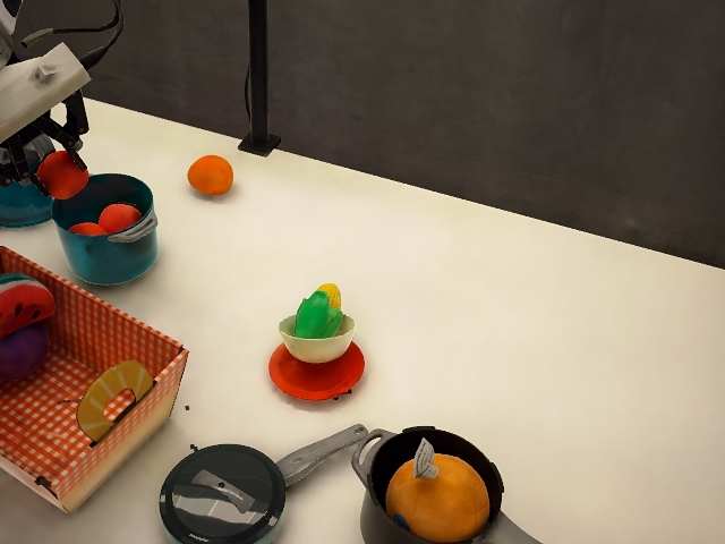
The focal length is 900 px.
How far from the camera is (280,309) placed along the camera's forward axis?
1.024 meters

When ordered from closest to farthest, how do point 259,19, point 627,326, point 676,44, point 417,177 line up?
point 627,326 → point 259,19 → point 676,44 → point 417,177

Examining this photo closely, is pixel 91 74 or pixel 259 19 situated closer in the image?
pixel 259 19

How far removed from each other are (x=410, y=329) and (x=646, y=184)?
83.6 centimetres

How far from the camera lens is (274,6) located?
65.44 inches

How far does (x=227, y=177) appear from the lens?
45.44 inches

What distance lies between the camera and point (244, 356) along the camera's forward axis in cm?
97.2

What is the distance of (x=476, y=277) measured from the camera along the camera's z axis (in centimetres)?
107.1

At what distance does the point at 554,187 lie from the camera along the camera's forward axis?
1736 millimetres

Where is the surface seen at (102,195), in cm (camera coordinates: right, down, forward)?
(-31.3, -9.2, 108.3)

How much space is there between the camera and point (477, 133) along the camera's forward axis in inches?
66.91

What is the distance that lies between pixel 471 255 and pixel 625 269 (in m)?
0.186

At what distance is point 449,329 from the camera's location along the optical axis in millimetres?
1008

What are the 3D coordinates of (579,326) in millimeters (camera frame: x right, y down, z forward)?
(245, 62, 1016)

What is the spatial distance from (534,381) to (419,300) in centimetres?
16.5

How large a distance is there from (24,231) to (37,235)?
1.9 centimetres

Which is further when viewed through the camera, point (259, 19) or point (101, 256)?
point (259, 19)
